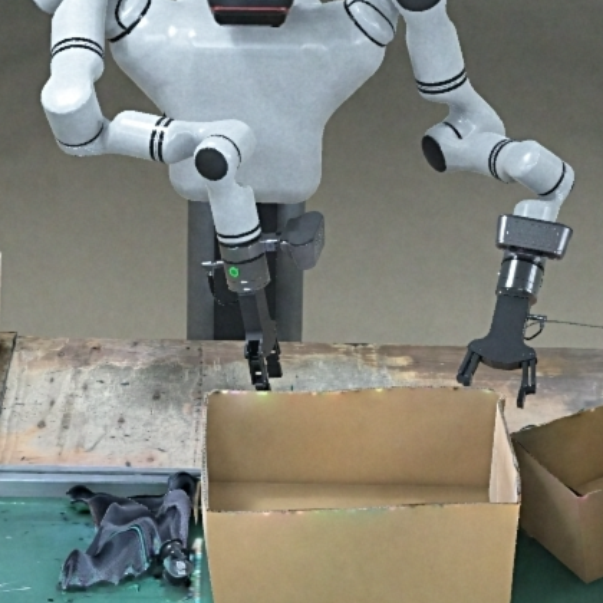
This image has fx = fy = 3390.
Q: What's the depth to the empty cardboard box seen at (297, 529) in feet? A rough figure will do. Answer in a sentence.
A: The z-distance from the camera to the empty cardboard box seen at (297, 529) is 13 ft.
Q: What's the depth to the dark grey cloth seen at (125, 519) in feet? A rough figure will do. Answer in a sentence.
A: The z-distance from the camera to the dark grey cloth seen at (125, 519) is 14 ft.
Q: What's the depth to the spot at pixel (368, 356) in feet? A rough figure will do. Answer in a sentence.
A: The z-distance from the camera to the spot at pixel (368, 356) is 15 ft.
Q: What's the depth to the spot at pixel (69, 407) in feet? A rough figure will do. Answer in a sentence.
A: The z-distance from the camera to the spot at pixel (69, 407) is 15 ft.
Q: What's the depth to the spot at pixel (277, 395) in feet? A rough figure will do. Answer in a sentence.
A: The z-distance from the camera to the spot at pixel (277, 395) is 14 ft.
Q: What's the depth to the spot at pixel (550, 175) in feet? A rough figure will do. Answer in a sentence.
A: The z-distance from the camera to the spot at pixel (550, 175) is 15 ft.
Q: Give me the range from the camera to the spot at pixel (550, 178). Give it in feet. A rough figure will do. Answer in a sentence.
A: In this image, the depth of the spot at pixel (550, 178) is roughly 15 ft.
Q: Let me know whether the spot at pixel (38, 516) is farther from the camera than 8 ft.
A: Yes
